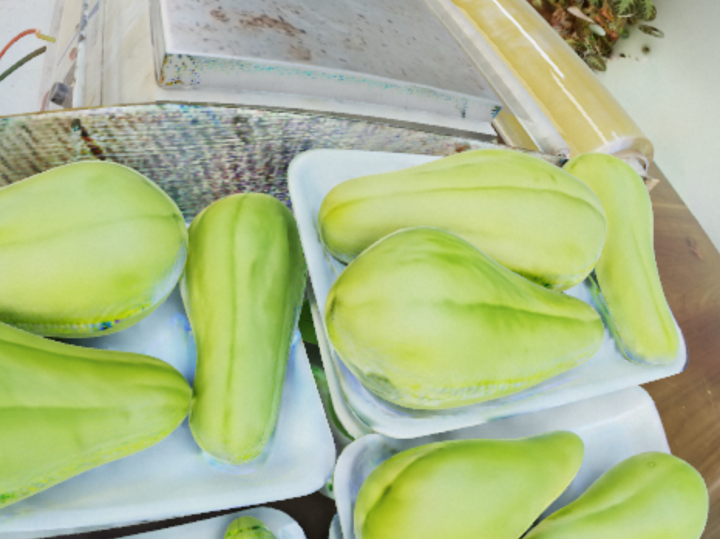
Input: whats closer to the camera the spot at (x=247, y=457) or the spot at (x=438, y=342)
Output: spot at (x=438, y=342)
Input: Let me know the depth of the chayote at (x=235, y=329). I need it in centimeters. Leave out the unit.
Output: 20.9
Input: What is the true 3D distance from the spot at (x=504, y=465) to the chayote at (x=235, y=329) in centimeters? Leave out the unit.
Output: 11.6
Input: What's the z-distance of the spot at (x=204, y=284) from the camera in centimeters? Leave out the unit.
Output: 21.5
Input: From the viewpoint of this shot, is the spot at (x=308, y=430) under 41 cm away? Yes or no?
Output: Yes.
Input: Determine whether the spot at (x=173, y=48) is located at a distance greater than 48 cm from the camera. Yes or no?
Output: No.
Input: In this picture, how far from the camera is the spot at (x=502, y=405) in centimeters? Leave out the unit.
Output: 20.0
